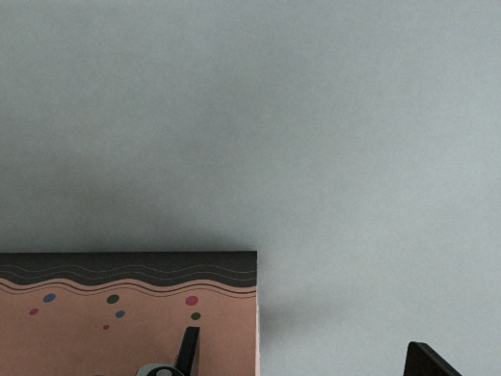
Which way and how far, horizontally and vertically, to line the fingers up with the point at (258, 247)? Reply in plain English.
The alignment correction needed for the point at (258, 247) in the tool frame is 1.2 cm to the left and 2.5 cm up.
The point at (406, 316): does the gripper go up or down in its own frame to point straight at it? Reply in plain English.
In the gripper's own frame, pointing straight at the point at (406, 316) requires the gripper to move down.
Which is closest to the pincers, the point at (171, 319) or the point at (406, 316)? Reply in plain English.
Looking at the point at (171, 319) and the point at (406, 316), the one closer to the robot's fingers is the point at (171, 319).
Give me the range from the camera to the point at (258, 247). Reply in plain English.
The estimated depth of the point at (258, 247) from the camera is 23.9 cm.
